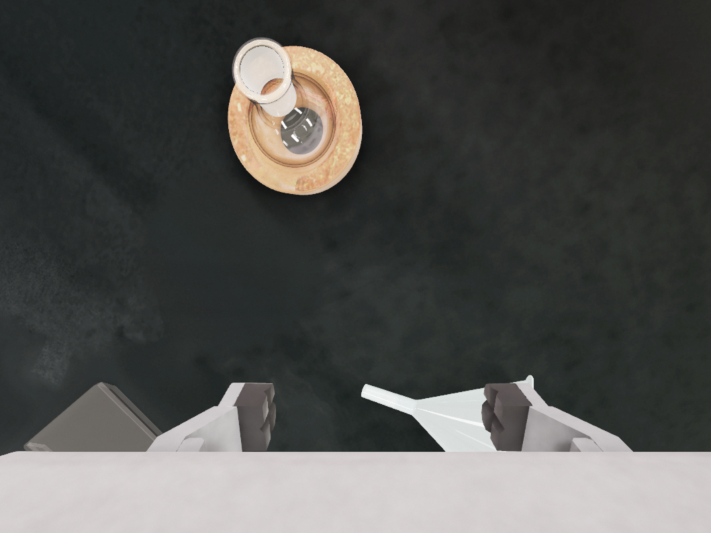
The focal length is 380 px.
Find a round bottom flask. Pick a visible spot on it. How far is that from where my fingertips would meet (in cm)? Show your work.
Where the fingertips would meet: at (378, 397), depth ≈ 14.3 cm
Round bottom flask: at (292, 98), depth ≈ 17.5 cm
Ahead = object depth - fingertip depth = 17.5 - 14.3 = 3.2 cm
Right of the fingertips ≈ -3.8 cm
Down from the fingertips ≈ -13.0 cm
Total distance = √(ahead² + right² + down²) = √(3.2² + (-3.8)² + (-13.0)²) = 13.9 cm
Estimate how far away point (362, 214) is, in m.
0.26
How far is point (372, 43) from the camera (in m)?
0.23
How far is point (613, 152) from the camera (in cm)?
24.3
